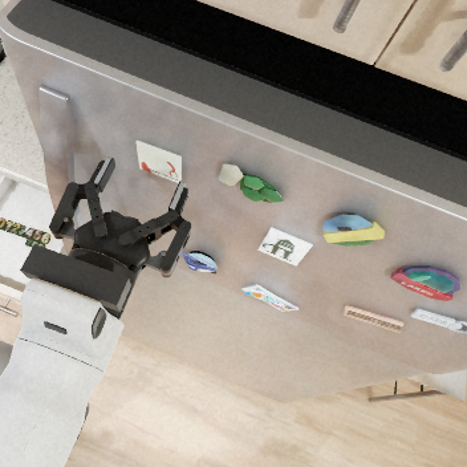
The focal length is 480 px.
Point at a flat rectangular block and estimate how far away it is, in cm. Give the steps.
Pixel: (151, 159)
Edges: (138, 154), (181, 170)
Apparent span = √((181 - 138)² + (170 - 154)²) = 46 px
True span ≈ 5.5 cm
Distance from the camera = focal length × true span / apparent span = 480 × 5.5 / 46 = 57.4 cm
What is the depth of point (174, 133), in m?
0.505
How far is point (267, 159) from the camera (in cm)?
48.0
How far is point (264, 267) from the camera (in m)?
0.718
